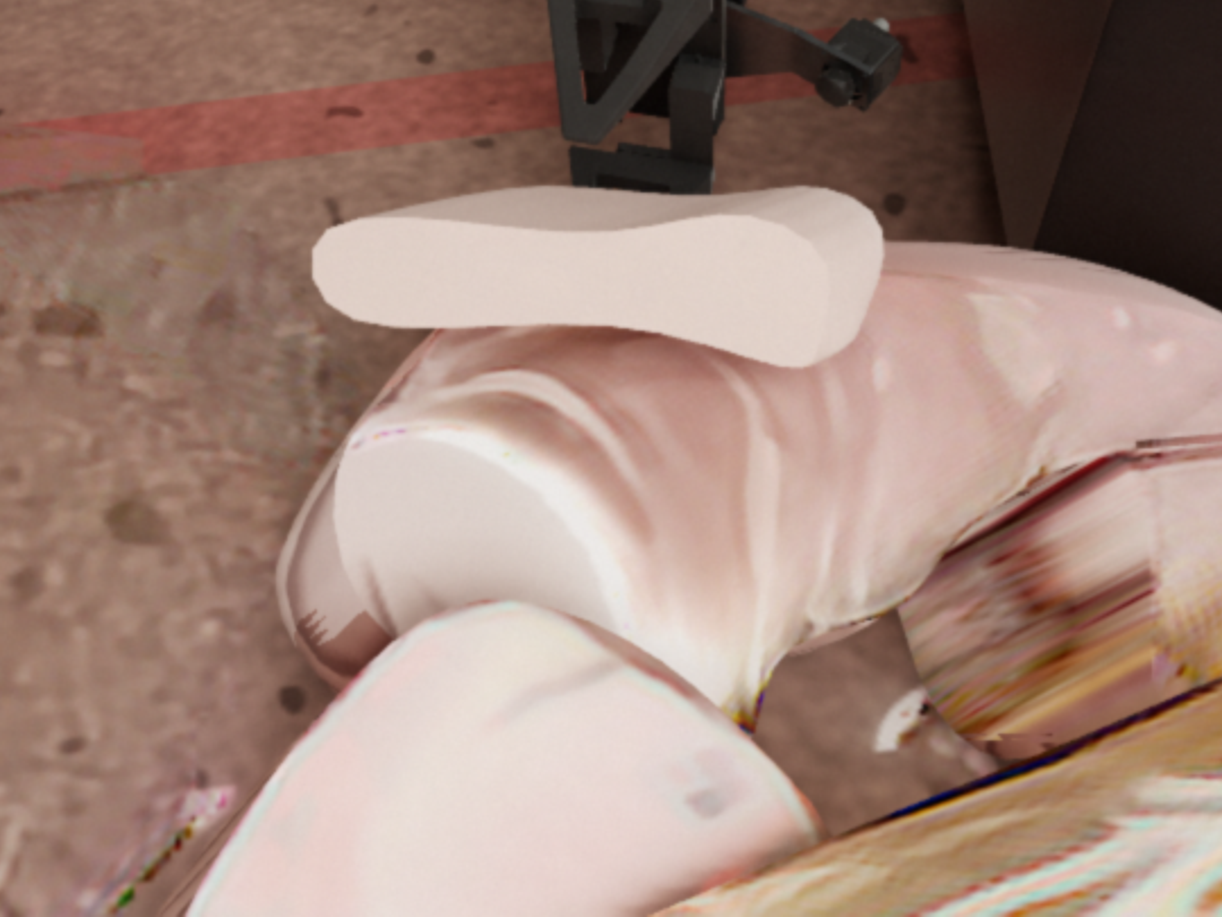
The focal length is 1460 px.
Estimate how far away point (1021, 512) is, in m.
0.528
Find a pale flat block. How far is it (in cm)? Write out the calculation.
Pixel: (652, 247)
Opposite edges: (312, 276), (880, 276)
Apparent span = 880 - 312 = 568 px
Physical span ≈ 19.3 cm
Depth = focal length · physical span / apparent span = 1460 · 19.3 / 568 = 49.6 cm
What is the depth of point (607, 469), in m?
0.488
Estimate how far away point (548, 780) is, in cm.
42.8
